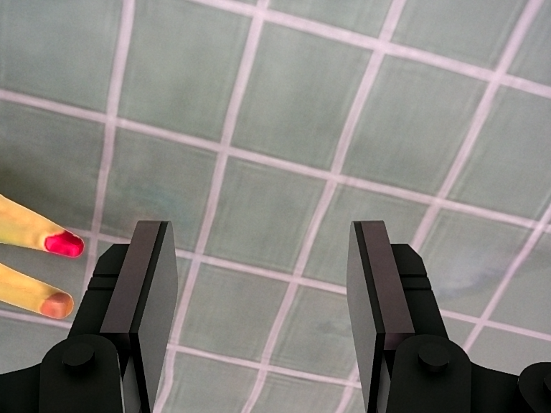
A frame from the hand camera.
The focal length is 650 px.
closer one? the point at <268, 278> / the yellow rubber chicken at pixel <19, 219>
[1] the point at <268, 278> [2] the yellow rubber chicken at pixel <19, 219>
[2]
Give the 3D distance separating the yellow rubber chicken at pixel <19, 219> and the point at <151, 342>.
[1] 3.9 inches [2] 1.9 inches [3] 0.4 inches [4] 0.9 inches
[1]
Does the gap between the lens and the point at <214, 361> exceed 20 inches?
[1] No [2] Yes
[1]
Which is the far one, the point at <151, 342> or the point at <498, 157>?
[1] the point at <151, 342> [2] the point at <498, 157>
[2]
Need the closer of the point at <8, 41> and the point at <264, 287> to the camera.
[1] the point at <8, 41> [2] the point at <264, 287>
[1]
